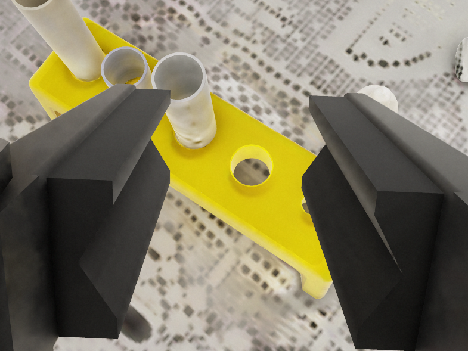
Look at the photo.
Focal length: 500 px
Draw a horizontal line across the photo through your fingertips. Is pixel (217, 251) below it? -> Yes.
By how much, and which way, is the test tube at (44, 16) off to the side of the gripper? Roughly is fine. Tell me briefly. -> About 6 cm to the left.
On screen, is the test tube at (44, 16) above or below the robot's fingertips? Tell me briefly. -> In the picture, the test tube at (44, 16) is above the robot's fingertips.
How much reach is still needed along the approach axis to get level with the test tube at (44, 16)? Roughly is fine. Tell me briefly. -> Estimated 6 cm.
